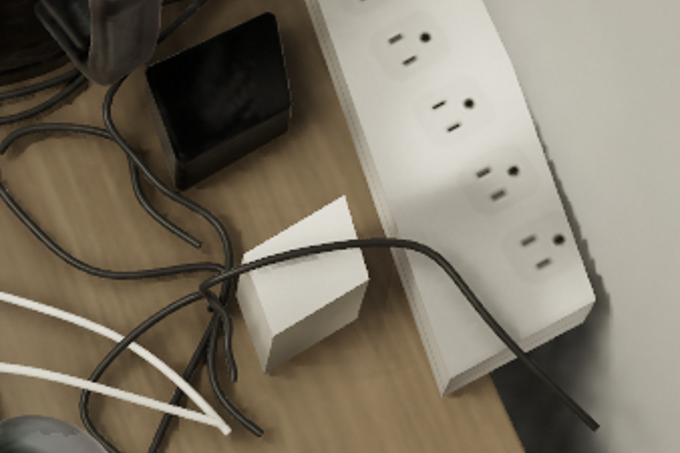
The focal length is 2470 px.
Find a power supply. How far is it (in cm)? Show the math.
Pixel: (224, 97)
Opposite edges: (157, 133), (287, 72)
Span in the image = sqrt((287 - 157)^2 + (133 - 72)^2) = 144 px
Real span ≈ 6.6 cm
Depth = focal length * real span / span in the image = 2470 * 6.6 / 144 = 113.2 cm
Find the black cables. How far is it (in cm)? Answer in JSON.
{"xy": [137, 162], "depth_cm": 112.7}
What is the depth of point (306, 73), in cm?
116.0
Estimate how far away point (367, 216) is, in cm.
113.7
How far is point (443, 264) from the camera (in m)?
1.077
